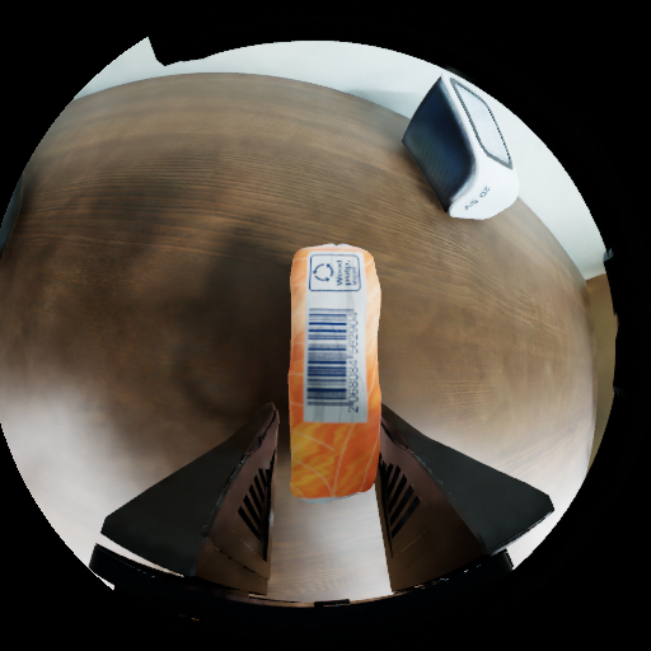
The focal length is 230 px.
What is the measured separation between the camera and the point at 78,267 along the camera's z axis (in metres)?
0.076

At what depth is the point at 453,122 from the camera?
0.109 metres

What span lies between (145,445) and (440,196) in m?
0.252

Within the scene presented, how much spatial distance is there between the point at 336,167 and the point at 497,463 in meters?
0.270

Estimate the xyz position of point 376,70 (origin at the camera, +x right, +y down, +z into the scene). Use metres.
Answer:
(0.056, -0.276, 0.140)

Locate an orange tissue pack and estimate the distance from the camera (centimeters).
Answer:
(343,293), 6.2 centimeters

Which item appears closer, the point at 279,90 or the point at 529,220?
the point at 279,90

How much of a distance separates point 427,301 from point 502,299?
10.4 centimetres

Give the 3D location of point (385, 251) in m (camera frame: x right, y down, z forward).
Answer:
(0.037, -0.045, 0.135)

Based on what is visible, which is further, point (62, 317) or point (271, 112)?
point (271, 112)

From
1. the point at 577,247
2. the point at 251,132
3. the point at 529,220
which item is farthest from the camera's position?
the point at 577,247

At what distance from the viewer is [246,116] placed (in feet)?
0.415

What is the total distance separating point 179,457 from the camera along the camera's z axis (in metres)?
0.081

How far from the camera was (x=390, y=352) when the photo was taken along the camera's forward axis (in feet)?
0.401

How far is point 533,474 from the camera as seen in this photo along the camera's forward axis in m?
0.159

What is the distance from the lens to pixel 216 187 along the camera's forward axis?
0.109 m

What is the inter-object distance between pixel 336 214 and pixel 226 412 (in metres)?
0.122

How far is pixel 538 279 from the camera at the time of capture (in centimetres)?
21.8
